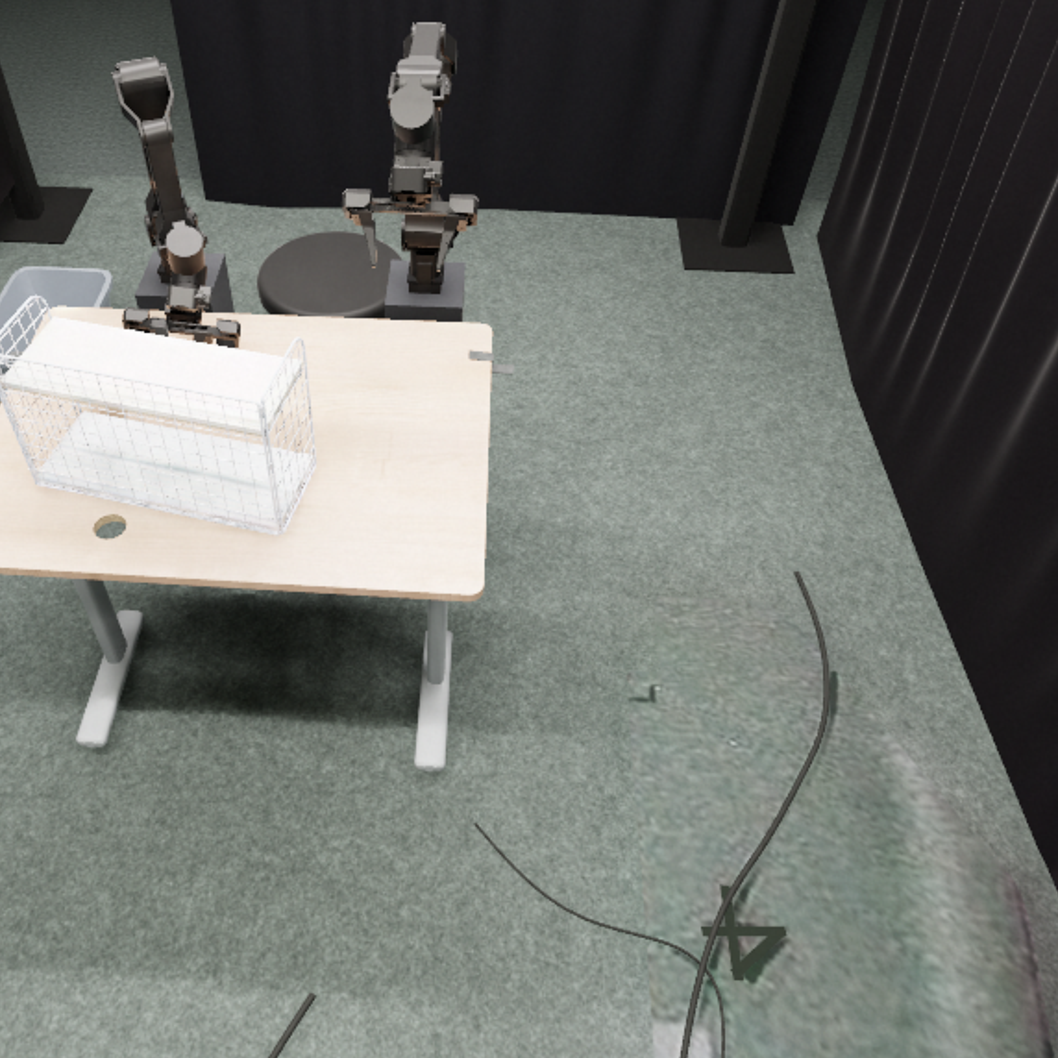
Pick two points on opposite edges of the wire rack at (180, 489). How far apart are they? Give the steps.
Actual span ≈ 25.2 cm
Opposite edges: (133, 504), (160, 335)
Apparent span = sqrt((160 - 133)^2 + (504 - 335)^2) = 171 px
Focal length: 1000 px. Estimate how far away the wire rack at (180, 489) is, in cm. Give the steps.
Distance = focal length * actual span / apparent span = 1000 * 25.2 / 171 = 147.4 cm
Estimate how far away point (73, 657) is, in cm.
210.6
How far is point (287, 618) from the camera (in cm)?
216.2
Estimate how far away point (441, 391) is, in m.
1.640
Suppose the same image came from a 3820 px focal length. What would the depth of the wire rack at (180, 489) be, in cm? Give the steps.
Distance = focal length * actual span / apparent span = 3820 * 25.2 / 171 = 562.9 cm
